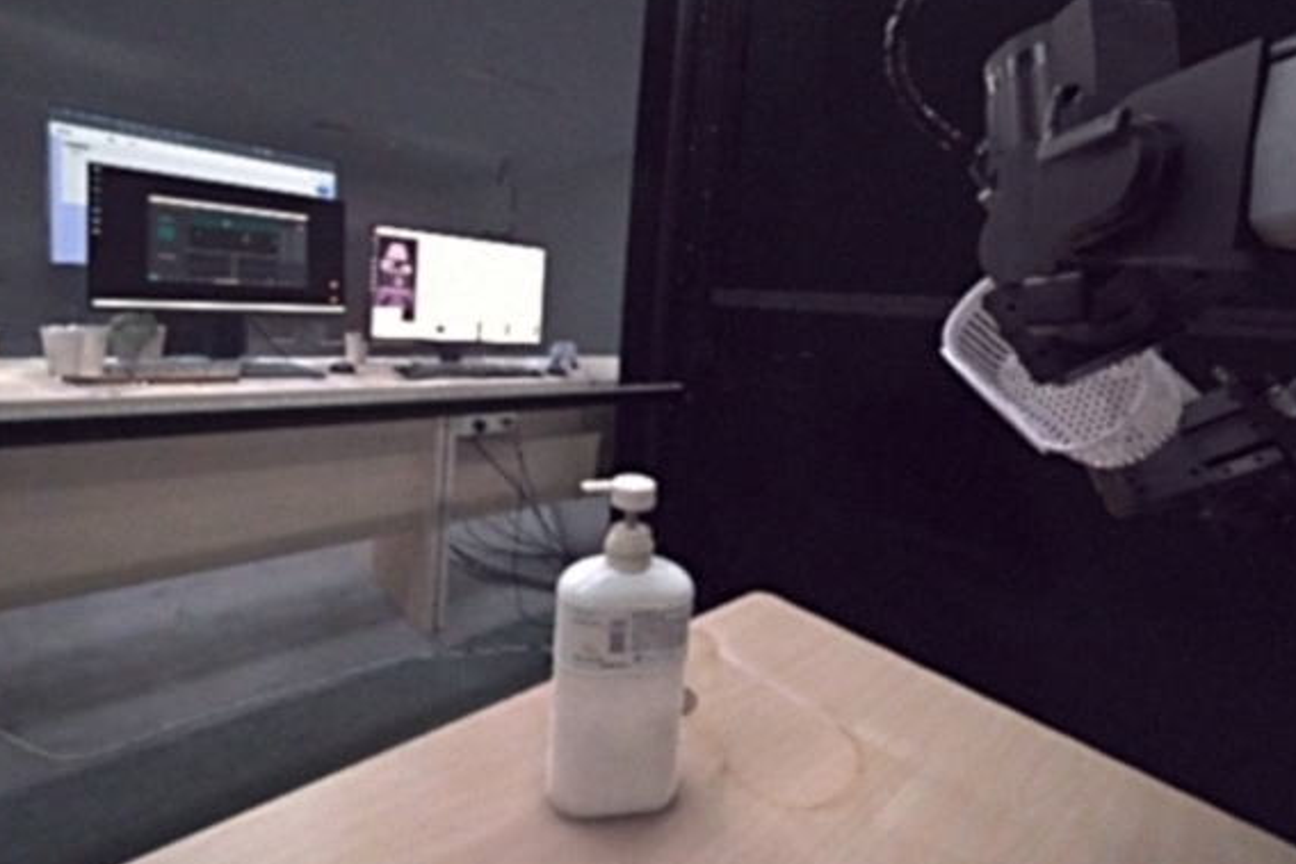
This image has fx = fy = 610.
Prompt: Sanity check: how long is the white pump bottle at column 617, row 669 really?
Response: Around 6.9 inches long.

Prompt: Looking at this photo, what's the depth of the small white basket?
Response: 14.2 inches from the camera.

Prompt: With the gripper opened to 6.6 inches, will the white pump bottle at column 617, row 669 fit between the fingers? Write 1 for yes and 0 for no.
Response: 1

